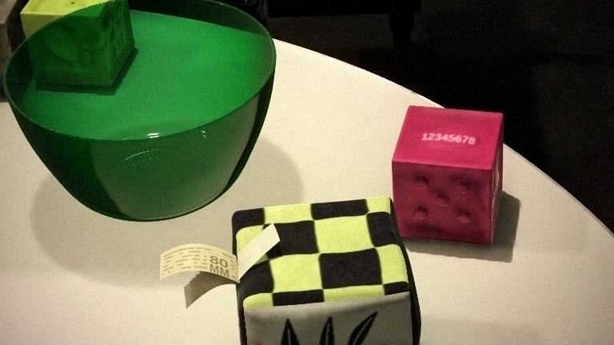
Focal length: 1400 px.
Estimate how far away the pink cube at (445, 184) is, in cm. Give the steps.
Real span ≈ 7.4 cm
Endpoints: (441, 240), (452, 108)
Span in the image = √((452 - 441)² + (240 - 108)²) = 132 px
Distance = focal length · real span / span in the image = 1400 · 7.4 / 132 = 78.5 cm
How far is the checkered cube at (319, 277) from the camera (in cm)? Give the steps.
Real span ≈ 10.8 cm
Endpoints: (184, 290), (411, 269)
Span in the image = √((411 - 184)² + (290 - 269)²) = 228 px
Distance = focal length · real span / span in the image = 1400 · 10.8 / 228 = 66.3 cm
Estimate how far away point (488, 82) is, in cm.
223.1
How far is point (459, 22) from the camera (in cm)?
238.6
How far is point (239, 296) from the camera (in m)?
0.630
